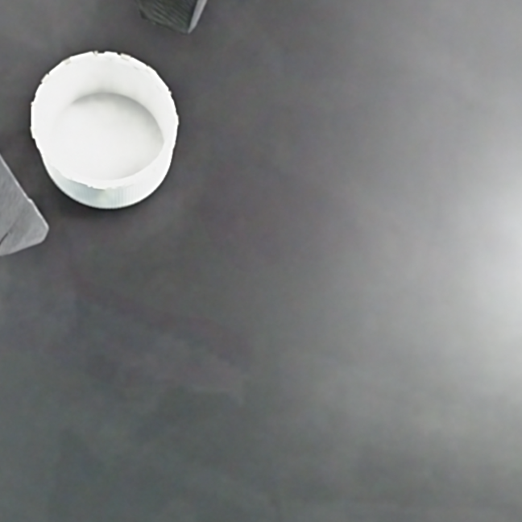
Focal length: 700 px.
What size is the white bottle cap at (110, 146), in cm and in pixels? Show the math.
True span ≈ 3.3 cm
Endpoints: (84, 54), (127, 205)
Apparent span = sqrt((127 - 84)^2 + (205 - 54)^2) = 157 px
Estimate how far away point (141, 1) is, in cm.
14.5
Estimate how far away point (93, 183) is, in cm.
14.5
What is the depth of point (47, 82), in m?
0.148
